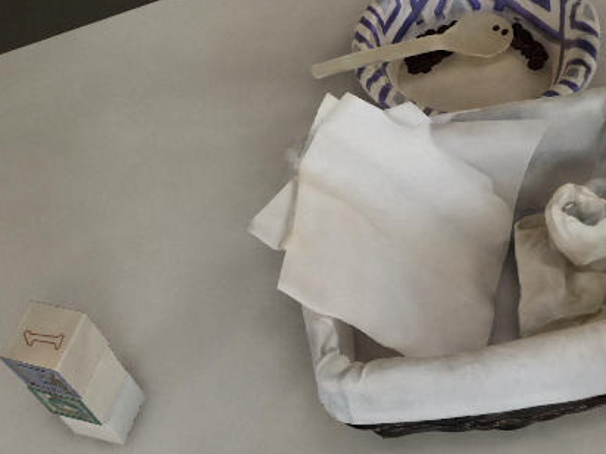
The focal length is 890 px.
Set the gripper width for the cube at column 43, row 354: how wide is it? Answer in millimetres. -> ~41 millimeters
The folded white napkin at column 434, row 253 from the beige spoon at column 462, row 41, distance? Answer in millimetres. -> ~197 millimeters
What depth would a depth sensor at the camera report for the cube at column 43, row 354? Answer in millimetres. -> ~390 millimeters
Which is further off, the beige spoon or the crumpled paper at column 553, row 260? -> the beige spoon
